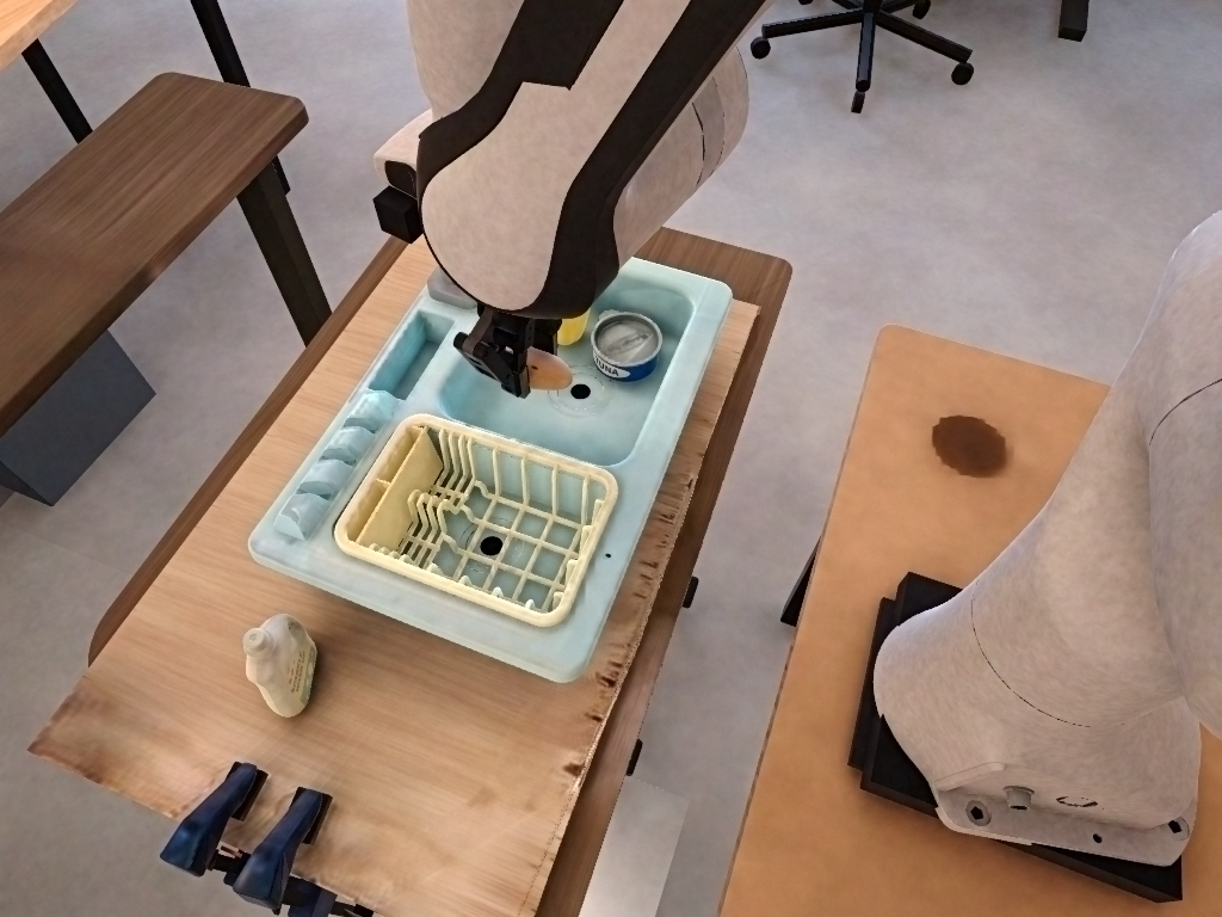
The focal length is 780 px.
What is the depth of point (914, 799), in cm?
53.8
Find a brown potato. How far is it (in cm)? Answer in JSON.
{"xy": [544, 367], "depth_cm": 61.5}
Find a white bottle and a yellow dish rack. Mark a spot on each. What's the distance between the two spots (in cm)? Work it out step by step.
White bottle: at (296, 672), depth ≈ 55.9 cm
Yellow dish rack: at (375, 521), depth ≈ 57.4 cm
Offset across the image ≈ 11.9 cm
Depth offset = 57.4 − 55.9 = 1.5 cm
Total distance = √(offset across the image² + depth offset²) = √(11.9² + 1.5²) = 12.0 cm
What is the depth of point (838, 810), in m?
0.56
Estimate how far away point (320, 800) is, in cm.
53.2
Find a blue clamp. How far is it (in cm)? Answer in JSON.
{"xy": [272, 859], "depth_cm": 48.7}
